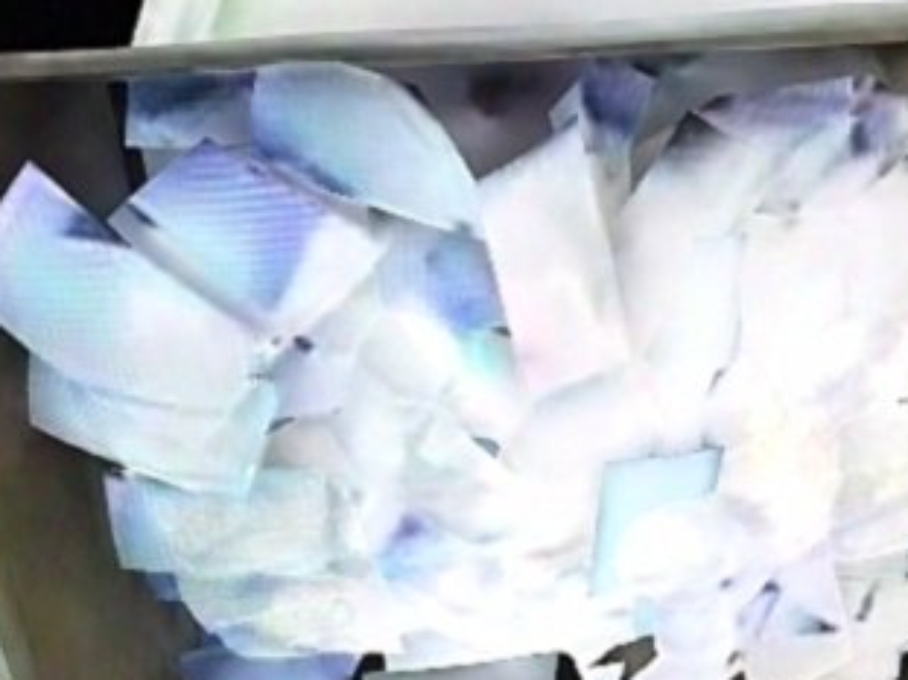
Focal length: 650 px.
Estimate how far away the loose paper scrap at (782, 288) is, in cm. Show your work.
Actual span ≈ 2.3 cm
Endpoints: (777, 329), (793, 219)
Span in the image = sqrt((793 - 777)^2 + (329 - 219)^2) = 111 px
Distance from the camera = focal length * actual span / span in the image = 650 * 2.3 / 111 = 13.5 cm
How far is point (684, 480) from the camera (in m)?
0.14
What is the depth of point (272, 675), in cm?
16.5
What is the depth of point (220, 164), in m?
0.11
